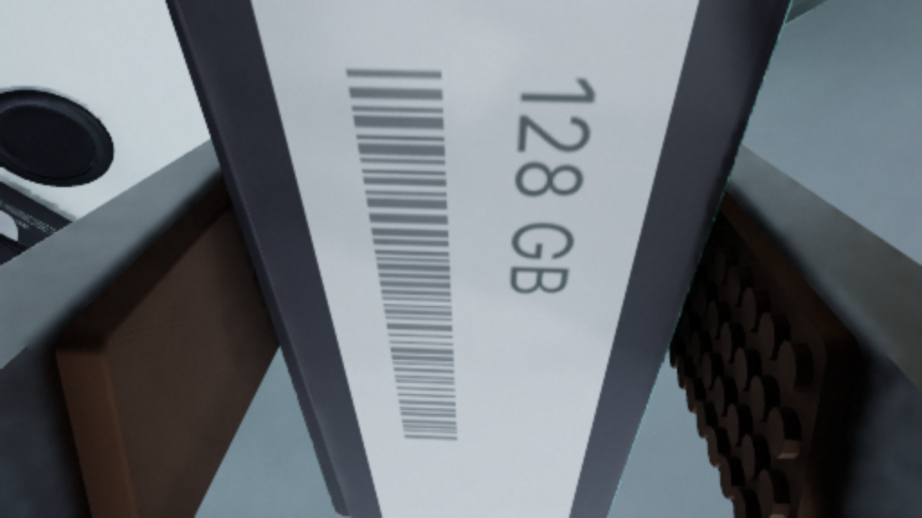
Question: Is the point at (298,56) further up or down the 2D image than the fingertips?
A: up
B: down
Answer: A

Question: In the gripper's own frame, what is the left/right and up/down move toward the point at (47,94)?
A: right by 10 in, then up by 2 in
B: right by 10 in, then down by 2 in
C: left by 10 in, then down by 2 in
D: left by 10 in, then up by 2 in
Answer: C

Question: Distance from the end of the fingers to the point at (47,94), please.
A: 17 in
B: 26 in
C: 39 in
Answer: A

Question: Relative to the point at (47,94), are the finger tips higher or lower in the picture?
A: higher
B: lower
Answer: B

